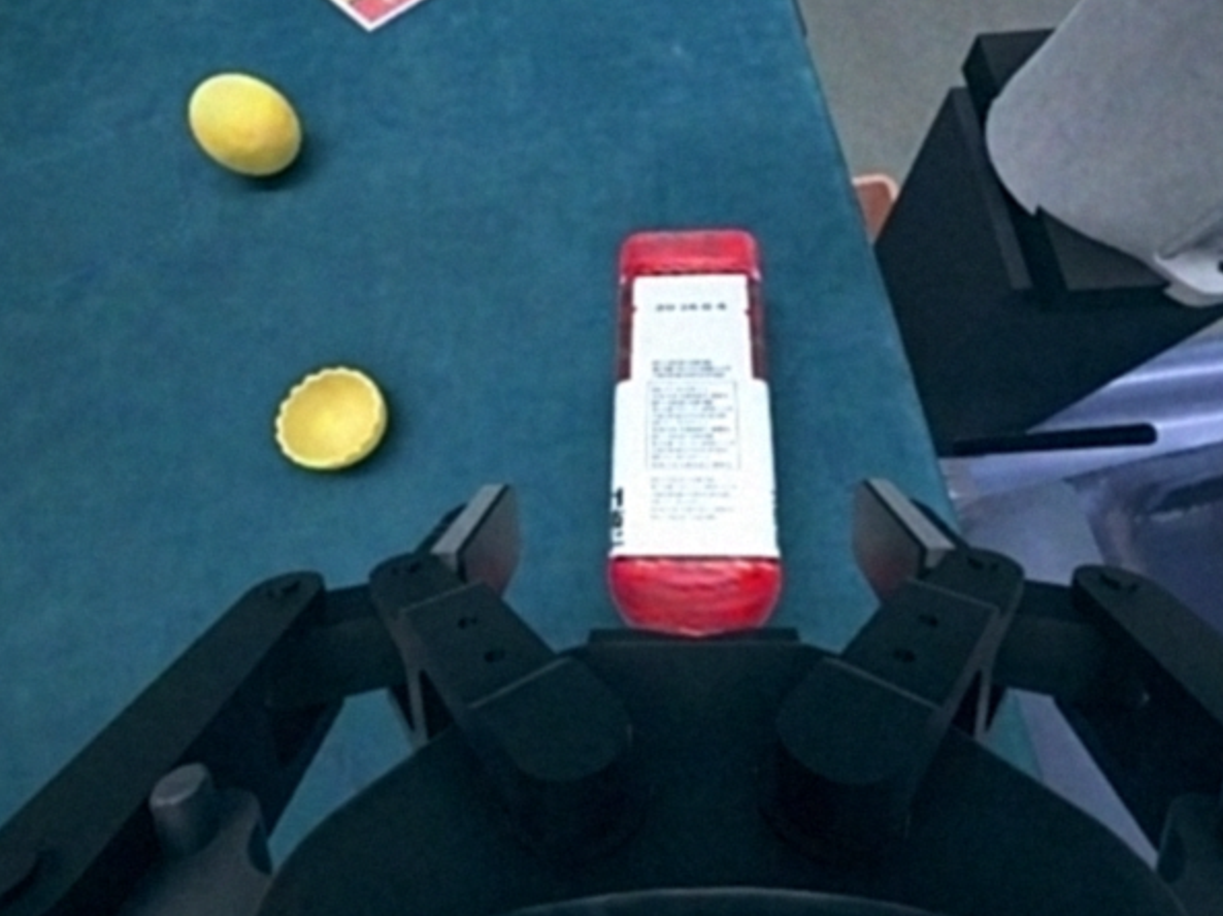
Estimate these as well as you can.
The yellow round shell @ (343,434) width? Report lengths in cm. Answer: 4.9 centimetres or so.
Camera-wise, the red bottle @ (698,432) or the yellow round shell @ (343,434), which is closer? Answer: Should be the red bottle.
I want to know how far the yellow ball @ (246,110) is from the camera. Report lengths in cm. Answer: Its depth is about 30.4 centimetres.
